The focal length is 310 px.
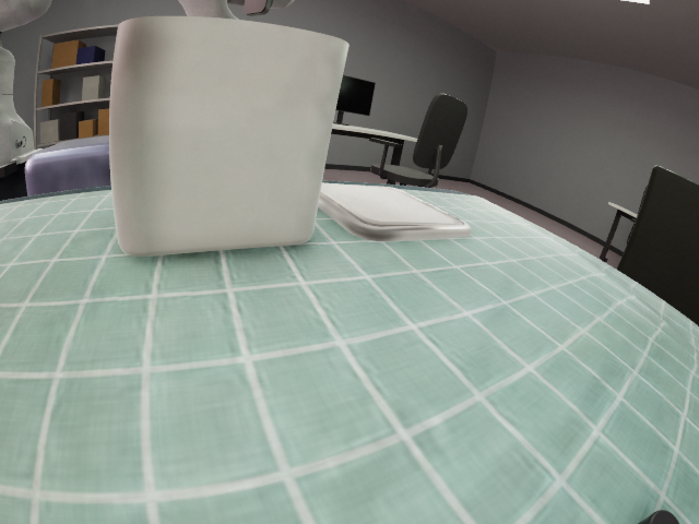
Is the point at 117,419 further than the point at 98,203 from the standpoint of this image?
No

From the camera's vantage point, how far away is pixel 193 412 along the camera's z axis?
0.266ft

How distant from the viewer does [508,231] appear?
33.4 centimetres

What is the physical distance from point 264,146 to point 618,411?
0.23 m

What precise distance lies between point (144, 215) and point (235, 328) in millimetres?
86

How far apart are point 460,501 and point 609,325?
192 mm

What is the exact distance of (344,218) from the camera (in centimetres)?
24.7

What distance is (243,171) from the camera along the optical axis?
15.9 cm

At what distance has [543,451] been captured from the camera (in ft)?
0.27

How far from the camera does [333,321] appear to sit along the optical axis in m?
0.14

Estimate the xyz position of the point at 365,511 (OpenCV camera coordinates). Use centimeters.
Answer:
(0.4, 6.6, 6.3)

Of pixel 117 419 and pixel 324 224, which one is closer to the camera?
pixel 117 419

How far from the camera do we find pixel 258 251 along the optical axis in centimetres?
18.6

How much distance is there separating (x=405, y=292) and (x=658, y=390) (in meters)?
0.18

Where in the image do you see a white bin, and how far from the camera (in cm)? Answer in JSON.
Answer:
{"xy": [224, 175], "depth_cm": 15.5}

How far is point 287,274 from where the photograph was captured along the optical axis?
0.550 feet

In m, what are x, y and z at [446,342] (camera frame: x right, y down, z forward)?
(0.045, 0.037, 0.135)
